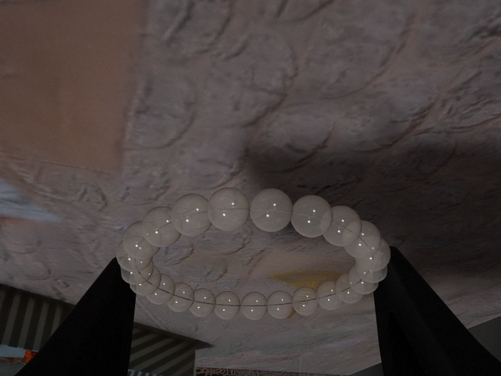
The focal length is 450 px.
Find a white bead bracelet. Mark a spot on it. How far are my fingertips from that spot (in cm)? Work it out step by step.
Where the fingertips would meet: at (253, 265), depth ≈ 11.4 cm
White bead bracelet: at (368, 252), depth ≈ 9.2 cm
Forward = object depth - fingertip depth = 9.2 - 11.4 = -2.2 cm
Right of the fingertips ≈ 2.3 cm
Down from the fingertips ≈ -0.7 cm
Distance = √(forward² + right² + down²) = √((-2.2)² + 2.3² + (-0.7)²) = 3.3 cm
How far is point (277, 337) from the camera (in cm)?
44.0
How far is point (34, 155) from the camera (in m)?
0.18
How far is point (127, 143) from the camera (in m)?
0.18
